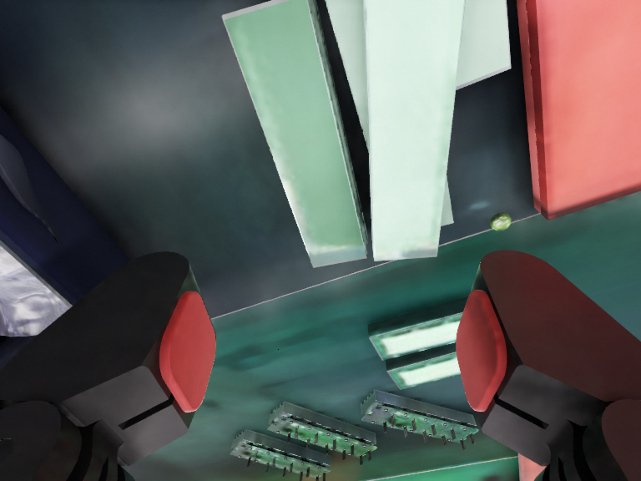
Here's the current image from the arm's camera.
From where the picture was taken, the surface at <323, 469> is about 20.0 in away.
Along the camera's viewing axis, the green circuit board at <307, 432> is 17.1 in out.
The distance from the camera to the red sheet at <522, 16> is 6.7 in.
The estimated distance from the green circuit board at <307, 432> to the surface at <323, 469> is 5.1 in.
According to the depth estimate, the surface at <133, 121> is 8.8 in from the camera.
